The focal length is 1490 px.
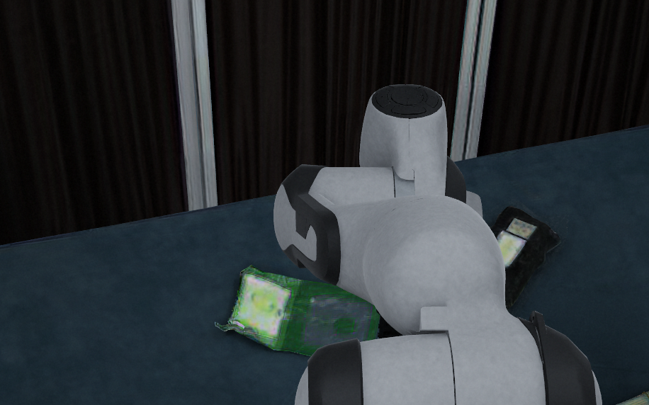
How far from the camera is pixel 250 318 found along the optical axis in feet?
6.62

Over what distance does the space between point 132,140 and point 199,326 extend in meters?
0.49

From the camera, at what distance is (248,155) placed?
245.4cm

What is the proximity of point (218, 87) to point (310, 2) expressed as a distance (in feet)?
0.65

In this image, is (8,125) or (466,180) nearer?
(466,180)

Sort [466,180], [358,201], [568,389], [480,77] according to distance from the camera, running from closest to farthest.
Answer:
[568,389]
[358,201]
[466,180]
[480,77]

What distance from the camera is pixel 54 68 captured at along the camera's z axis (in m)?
2.34

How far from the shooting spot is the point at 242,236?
2147mm

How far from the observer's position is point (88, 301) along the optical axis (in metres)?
2.06

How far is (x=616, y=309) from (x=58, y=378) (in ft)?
2.49

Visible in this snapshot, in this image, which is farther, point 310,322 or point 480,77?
point 480,77

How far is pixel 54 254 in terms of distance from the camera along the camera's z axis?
2.12 meters

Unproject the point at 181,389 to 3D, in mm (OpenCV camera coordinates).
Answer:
(-187, 244, 1949)

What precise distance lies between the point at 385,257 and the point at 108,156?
4.585 ft

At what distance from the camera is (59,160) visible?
2.48 meters

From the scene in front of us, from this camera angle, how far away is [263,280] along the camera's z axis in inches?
80.91

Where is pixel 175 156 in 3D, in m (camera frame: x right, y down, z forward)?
(-0.241, -0.074, 2.417)

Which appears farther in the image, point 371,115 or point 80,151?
point 80,151

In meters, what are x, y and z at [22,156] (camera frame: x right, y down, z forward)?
(-0.502, -0.077, 2.480)

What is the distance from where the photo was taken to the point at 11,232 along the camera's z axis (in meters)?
2.63

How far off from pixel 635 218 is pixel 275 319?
557mm

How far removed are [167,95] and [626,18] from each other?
2.480 feet

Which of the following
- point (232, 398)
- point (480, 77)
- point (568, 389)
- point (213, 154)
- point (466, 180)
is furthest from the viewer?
point (480, 77)
